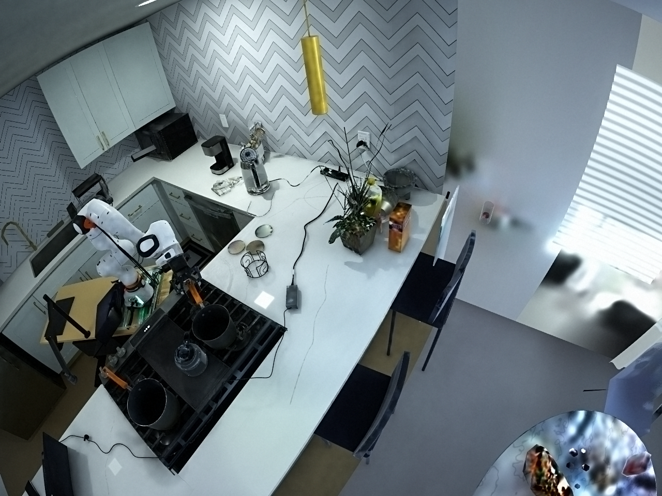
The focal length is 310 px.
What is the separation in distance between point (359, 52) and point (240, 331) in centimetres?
148.5

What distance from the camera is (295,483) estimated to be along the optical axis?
4.877 ft

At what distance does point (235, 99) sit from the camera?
208.6 centimetres

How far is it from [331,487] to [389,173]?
1.92 m

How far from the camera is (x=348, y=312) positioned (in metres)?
1.27

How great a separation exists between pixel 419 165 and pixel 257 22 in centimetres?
133.4

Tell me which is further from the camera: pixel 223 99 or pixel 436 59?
pixel 223 99

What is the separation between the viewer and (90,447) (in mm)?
866

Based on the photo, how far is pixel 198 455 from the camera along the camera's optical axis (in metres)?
0.89

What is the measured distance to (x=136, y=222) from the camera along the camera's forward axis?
2.37m

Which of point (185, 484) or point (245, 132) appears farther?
point (245, 132)

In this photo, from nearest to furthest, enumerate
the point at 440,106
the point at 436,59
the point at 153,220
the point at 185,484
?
the point at 185,484 < the point at 436,59 < the point at 440,106 < the point at 153,220

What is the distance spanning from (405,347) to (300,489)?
119.9 cm

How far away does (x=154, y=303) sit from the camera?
1.61 m

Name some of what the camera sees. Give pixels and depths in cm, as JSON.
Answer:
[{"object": "potted plant", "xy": [354, 236], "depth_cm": 138.0}, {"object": "open laptop", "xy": [53, 451], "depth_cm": 71.4}, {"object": "gray pot", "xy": [216, 328], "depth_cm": 123.5}, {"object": "black chair", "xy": [433, 305], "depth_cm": 152.2}, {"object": "griddle plate", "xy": [169, 336], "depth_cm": 123.3}, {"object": "cast iron grate", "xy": [253, 323], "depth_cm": 124.3}]

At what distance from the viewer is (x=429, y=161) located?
63.86 inches

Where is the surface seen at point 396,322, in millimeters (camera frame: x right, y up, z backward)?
(485, -551, -2206)

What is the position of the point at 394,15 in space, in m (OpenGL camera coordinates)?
(0.298, 1.087, -1.129)
